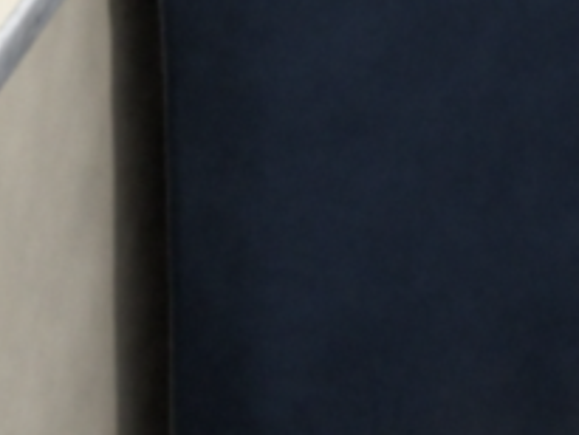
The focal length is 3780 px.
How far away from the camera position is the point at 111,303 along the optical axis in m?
3.732

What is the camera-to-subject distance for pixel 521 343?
382.1 centimetres

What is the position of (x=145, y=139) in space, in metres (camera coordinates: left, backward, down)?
(0.144, -3.765, -0.077)

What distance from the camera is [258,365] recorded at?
144.57 inches

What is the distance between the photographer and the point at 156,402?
3.980 m

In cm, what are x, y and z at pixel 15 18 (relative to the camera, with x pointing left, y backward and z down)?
(22.9, -315.7, -16.7)

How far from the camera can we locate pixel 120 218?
12.185 feet

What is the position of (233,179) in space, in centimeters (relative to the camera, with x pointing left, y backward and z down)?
(5.3, -356.4, -3.6)

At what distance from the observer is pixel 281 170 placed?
3.563 m

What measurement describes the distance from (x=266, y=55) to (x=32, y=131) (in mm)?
253

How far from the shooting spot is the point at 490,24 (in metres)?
3.593

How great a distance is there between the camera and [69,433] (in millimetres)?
3649

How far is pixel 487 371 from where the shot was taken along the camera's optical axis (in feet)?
12.512
